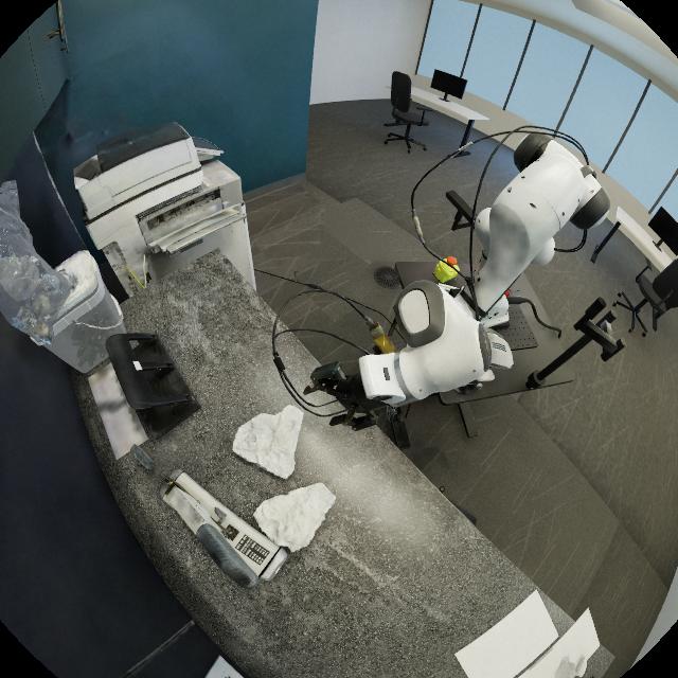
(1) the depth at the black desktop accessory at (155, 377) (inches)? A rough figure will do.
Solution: 27
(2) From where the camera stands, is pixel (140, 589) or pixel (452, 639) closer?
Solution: pixel (140, 589)
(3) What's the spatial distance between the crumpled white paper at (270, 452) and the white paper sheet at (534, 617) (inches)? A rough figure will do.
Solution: 32
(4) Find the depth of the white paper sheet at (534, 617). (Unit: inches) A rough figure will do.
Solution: 17
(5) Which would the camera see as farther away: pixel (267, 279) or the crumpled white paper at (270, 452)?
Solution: pixel (267, 279)
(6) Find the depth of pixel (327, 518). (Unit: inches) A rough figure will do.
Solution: 23
